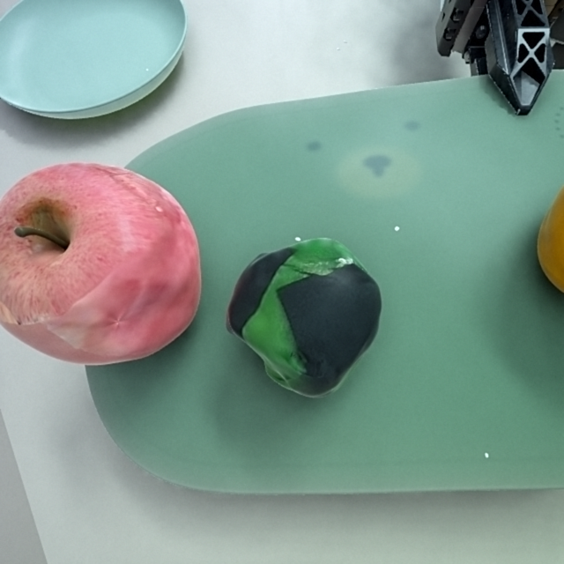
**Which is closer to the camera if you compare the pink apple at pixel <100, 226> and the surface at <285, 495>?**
The pink apple at pixel <100, 226>

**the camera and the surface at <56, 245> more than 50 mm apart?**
Yes

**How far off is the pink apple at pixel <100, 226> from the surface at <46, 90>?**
About 297 mm

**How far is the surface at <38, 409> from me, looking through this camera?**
About 183 mm

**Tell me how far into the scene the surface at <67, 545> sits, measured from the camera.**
About 159 mm

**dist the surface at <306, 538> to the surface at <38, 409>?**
About 182 mm

